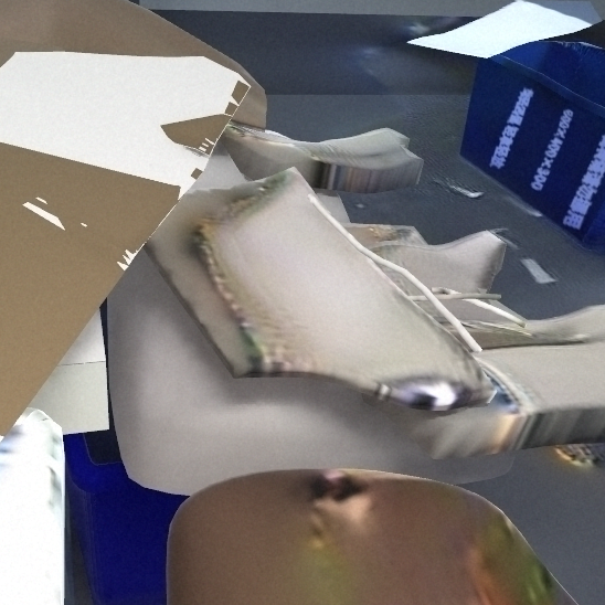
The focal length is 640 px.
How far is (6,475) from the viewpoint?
0.18 m

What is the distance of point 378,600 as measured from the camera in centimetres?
34.3

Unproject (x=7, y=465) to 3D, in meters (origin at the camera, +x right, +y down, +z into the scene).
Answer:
(-0.089, 0.049, 0.184)

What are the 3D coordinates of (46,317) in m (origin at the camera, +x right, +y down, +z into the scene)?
(-0.085, 0.005, 0.205)

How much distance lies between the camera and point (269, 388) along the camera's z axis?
48.0cm

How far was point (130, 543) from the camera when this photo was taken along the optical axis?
2.293ft

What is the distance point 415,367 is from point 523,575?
0.483ft

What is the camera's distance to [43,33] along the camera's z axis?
463 millimetres

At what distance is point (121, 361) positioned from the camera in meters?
0.50

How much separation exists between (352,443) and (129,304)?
0.693 ft

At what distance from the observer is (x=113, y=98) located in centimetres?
28.8

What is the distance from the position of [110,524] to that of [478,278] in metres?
0.47

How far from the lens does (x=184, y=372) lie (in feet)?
1.54

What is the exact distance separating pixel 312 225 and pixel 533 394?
20.7 centimetres

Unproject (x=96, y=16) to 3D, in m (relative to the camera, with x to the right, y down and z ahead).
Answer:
(-0.184, -0.255, 0.552)

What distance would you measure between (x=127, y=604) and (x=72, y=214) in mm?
716

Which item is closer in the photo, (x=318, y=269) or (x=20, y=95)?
(x=20, y=95)

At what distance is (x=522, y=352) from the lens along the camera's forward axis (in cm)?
55.9

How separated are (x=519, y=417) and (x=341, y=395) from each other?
5.06 inches
